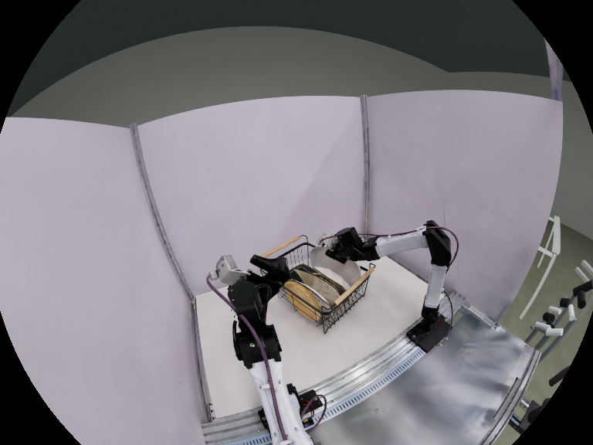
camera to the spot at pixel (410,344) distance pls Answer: 25.6 inches.
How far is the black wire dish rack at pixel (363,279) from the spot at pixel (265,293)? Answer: 18.1 inches.
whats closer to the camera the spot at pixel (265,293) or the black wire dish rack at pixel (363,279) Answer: The spot at pixel (265,293).
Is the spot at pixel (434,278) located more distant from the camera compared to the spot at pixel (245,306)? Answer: Yes.
